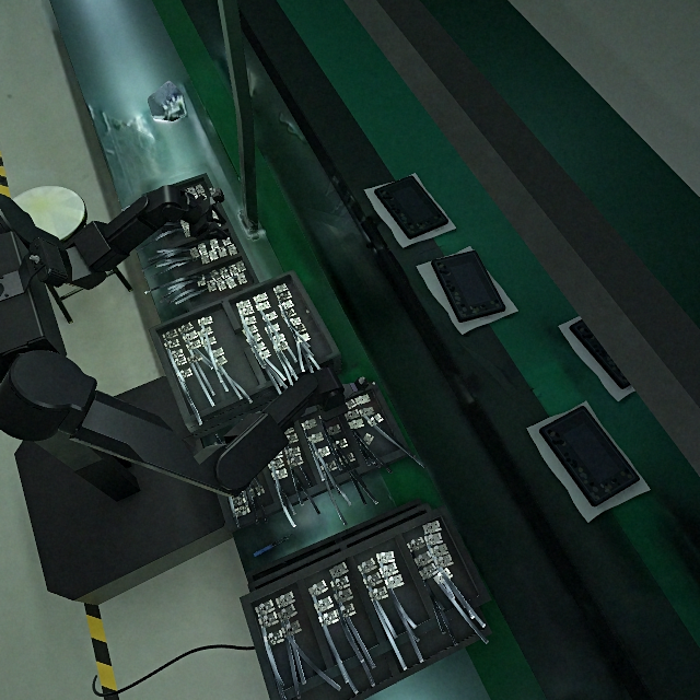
the spot at (x=303, y=126) to the large dark grey tray seen at (x=224, y=321) straight line - 0.9 meters
the black rectangular panel seen at (x=570, y=456) depth - 1.4 meters
the large dark grey tray seen at (x=224, y=321) observed depth - 1.5 meters
the spot at (x=491, y=289) camera depth - 1.7 meters
measured depth of the spot at (x=303, y=126) - 2.0 meters
